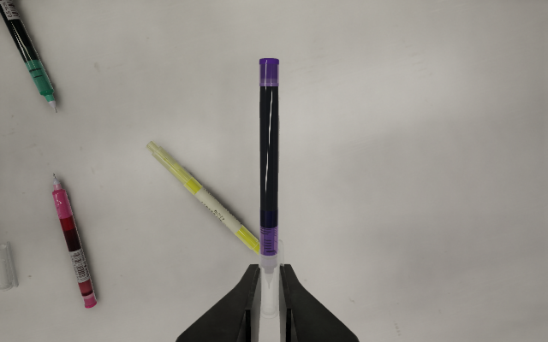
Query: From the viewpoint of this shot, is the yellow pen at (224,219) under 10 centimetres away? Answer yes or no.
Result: No
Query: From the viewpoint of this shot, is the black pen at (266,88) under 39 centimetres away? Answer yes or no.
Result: Yes
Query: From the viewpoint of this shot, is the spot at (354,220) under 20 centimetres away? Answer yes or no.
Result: No
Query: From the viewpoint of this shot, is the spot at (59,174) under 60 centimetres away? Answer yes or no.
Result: Yes
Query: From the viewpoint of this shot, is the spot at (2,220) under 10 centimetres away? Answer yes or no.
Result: No
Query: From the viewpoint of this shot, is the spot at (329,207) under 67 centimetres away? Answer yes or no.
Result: Yes
